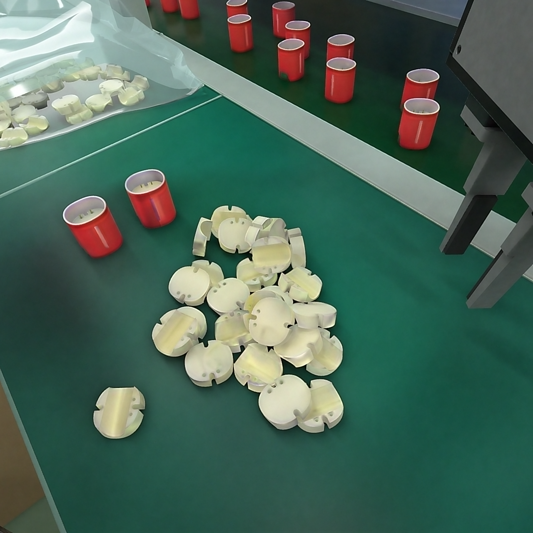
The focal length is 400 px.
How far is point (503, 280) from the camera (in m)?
0.205
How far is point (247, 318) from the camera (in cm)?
24.2
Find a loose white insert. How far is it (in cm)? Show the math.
Location: (182, 289)
Edges: (181, 303), (196, 269)
Span in pixels = sqrt((196 - 181)**2 + (303 - 269)**2) = 37 px
Actual span ~ 2.5 cm
Depth = focal length * actual span / span in pixels = 400 * 2.5 / 37 = 27.0 cm
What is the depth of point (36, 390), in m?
0.238
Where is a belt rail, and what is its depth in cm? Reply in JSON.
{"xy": [425, 190], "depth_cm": 32.6}
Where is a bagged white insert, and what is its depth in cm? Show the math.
Location: (103, 87)
Edges: (101, 91), (123, 84)
Span in pixels = sqrt((123 - 101)**2 + (91 - 84)**2) = 23 px
Actual span ~ 2.5 cm
Depth = focal length * actual span / span in pixels = 400 * 2.5 / 23 = 43.5 cm
